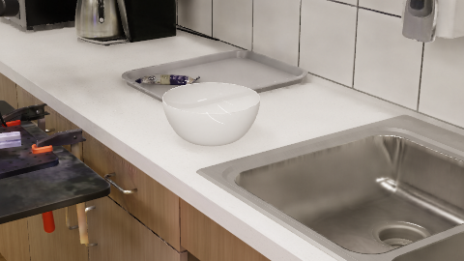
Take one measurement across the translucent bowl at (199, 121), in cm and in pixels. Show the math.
Physical size ≈ 18.0 cm
Edges: (165, 114), (256, 114)
Apparent size = 256 − 165 = 91 px
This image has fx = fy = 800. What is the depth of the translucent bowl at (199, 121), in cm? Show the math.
Depth = focal length × physical size ÷ apparent size = 800 × 18.0 ÷ 91 = 158.2 cm
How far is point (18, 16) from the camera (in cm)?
252.9
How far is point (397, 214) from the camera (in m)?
1.587
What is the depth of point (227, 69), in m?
2.107
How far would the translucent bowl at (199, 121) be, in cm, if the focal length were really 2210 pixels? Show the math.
Depth = focal length × physical size ÷ apparent size = 2210 × 18.0 ÷ 91 = 437.1 cm
